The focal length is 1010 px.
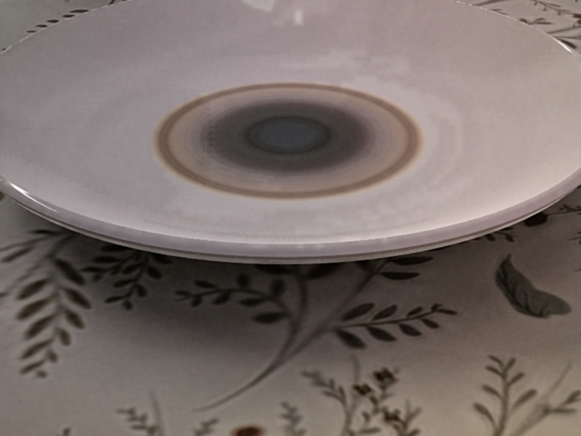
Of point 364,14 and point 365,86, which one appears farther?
point 364,14

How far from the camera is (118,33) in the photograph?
368mm

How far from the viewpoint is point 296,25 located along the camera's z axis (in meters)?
0.386

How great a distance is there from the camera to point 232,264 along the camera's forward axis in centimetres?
27.3

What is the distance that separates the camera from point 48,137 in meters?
0.308

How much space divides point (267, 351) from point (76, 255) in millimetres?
68

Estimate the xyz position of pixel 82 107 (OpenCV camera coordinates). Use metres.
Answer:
(-0.068, -0.036, 0.331)

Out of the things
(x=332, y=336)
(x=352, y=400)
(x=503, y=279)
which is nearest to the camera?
(x=352, y=400)

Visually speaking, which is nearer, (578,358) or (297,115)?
(578,358)

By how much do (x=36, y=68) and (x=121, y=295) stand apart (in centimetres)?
11.1

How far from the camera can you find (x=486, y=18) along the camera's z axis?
365 mm

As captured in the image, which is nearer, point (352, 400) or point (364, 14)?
point (352, 400)

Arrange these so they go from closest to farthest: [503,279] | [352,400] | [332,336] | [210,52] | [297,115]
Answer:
[352,400] < [332,336] < [503,279] < [297,115] < [210,52]

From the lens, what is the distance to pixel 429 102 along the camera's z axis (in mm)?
342

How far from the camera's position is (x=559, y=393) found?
22.7 cm

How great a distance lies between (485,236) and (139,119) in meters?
0.120

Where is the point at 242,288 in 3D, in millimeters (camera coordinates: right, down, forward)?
(-12, 18, 263)

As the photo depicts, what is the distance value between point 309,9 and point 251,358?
190mm

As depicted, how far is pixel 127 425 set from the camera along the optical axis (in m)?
0.218

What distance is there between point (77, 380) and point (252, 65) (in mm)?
170

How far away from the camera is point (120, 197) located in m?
0.282

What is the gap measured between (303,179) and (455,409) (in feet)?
0.320

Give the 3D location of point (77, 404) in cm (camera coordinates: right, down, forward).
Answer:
(-4.7, 4.1, 22.4)
